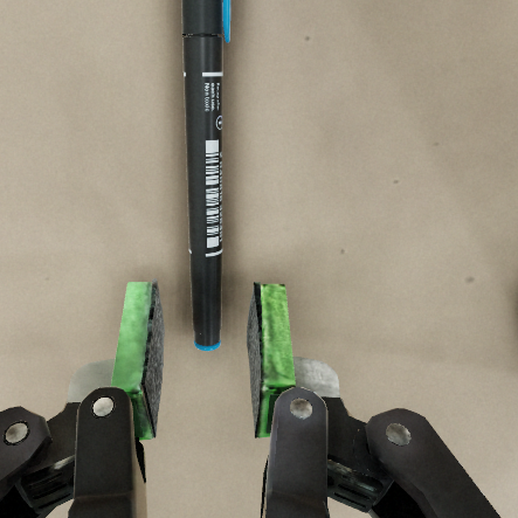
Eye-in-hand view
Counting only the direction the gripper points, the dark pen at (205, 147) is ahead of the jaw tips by 0.02 m.
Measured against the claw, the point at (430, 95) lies right.
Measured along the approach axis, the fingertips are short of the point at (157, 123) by 0.03 m.
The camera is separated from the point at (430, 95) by 0.14 m.
